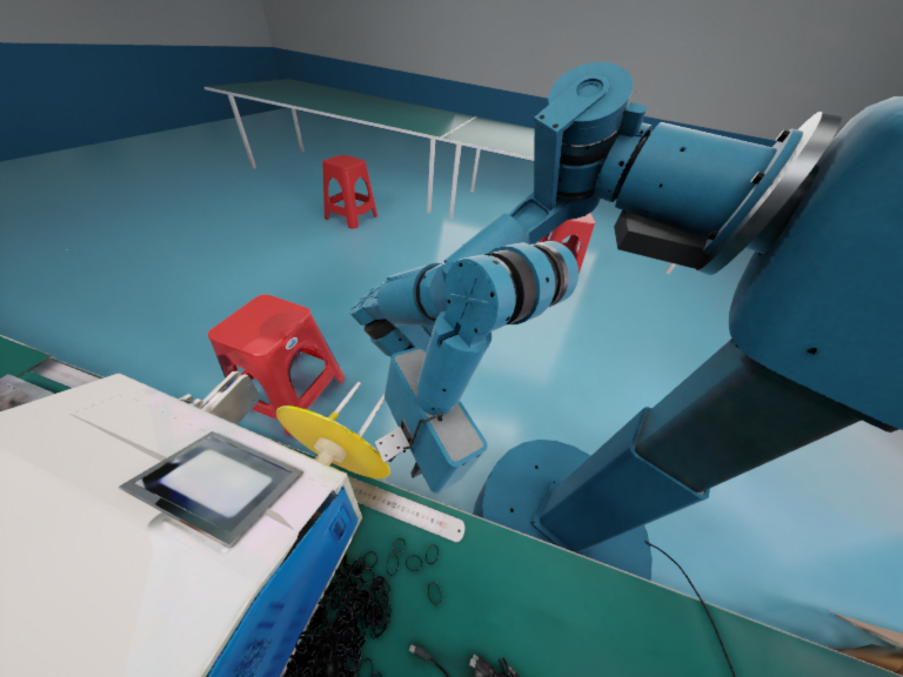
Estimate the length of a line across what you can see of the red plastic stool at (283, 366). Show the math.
Actual size: about 50.3 cm
Edge pixels: (241, 307), (310, 404)
Size in the image = sqrt((310 - 241)^2 + (404 - 307)^2) = 119 px
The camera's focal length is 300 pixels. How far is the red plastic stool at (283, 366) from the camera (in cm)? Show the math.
Depth = focal length * actual size / size in the image = 300 * 50.3 / 119 = 126.8 cm
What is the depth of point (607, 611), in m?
0.500
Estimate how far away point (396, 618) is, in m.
0.466
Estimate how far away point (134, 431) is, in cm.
36.7
